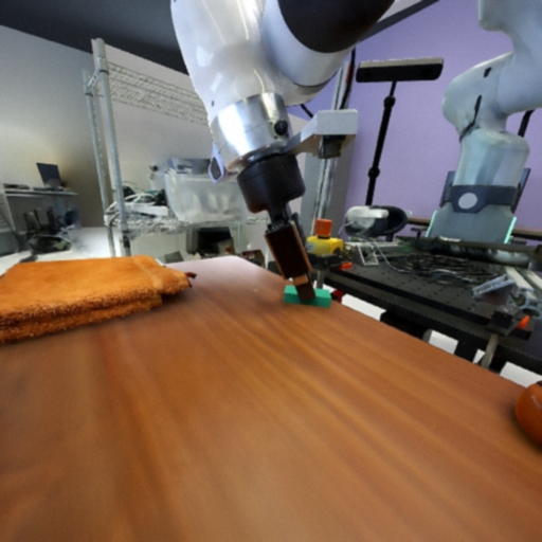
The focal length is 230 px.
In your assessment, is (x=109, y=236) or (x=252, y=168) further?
(x=109, y=236)

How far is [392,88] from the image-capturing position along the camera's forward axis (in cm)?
55.7

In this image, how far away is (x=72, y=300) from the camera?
221mm

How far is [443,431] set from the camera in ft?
0.492

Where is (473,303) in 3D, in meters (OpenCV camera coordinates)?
(0.310, 0.049, 0.358)

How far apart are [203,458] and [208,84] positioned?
1.010 ft

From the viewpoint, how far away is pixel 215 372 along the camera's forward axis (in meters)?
0.186

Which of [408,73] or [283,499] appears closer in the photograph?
[283,499]

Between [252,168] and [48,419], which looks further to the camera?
[252,168]

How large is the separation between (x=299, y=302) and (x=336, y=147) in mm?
183

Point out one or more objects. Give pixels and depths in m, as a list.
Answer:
- long dark cylinder (515, 256): 0.415 m
- orange folded towel (104, 292): 0.236 m
- headset (395, 220): 0.721 m

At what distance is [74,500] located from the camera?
4.18 inches

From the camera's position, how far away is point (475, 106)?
1.558 ft

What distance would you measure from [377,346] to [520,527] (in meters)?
0.132

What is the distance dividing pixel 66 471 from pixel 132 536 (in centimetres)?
5.0

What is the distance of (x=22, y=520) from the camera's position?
9.9cm

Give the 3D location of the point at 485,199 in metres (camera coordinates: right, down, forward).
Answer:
(0.434, -0.145, 0.474)

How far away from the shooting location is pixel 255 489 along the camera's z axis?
0.114 m
